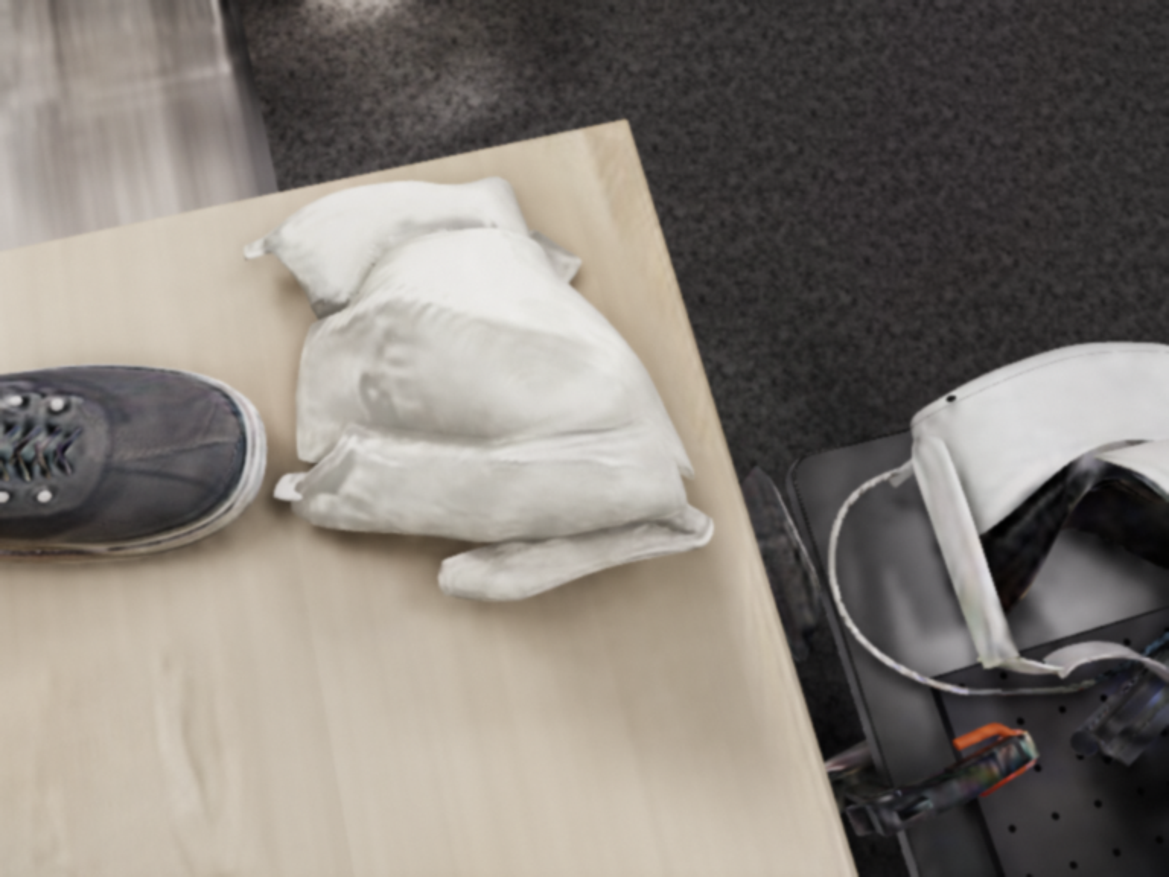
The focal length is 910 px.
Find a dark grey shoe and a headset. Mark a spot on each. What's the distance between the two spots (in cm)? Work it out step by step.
Dark grey shoe: pixel (102, 452), depth: about 37.6 cm
Headset: pixel (1012, 460), depth: about 47.1 cm
Offset across the image: about 42.1 cm
Depth offset = 47.1 - 37.6 = 9.5 cm
Total distance = sqrt(offset across the image^2 + depth offset^2) = sqrt(42.1^2 + 9.5^2) = 43.2 cm
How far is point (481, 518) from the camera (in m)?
0.369
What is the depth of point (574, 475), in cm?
36.3
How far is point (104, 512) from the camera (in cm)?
37.7
